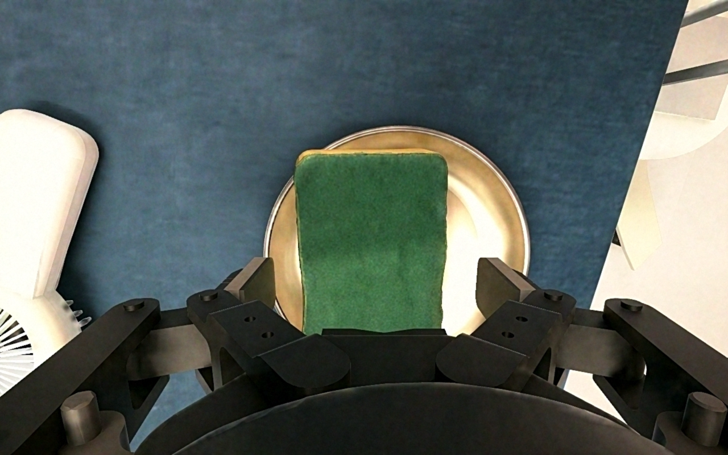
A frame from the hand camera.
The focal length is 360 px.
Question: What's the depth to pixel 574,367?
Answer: 10.1 centimetres

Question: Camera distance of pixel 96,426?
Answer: 6.4 centimetres

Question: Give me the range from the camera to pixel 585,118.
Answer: 18.4 centimetres

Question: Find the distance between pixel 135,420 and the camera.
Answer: 8.5 centimetres

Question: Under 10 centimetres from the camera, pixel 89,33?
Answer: no

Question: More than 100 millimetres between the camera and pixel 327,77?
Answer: yes

